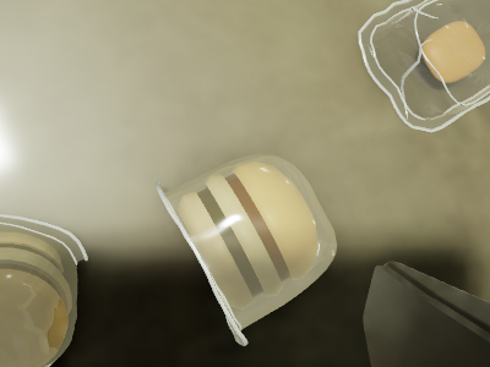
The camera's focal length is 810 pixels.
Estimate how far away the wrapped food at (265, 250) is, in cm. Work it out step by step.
Real size ≈ 3.1 cm
Edges: (221, 165), (291, 298)
Size in the image = √((291 - 221)² + (298 - 165)²) = 150 px
Distance from the camera = focal length · real size / size in the image = 810 · 3.1 / 150 = 16.7 cm
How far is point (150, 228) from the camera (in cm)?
19.2
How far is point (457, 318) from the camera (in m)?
0.070
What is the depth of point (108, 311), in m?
0.189
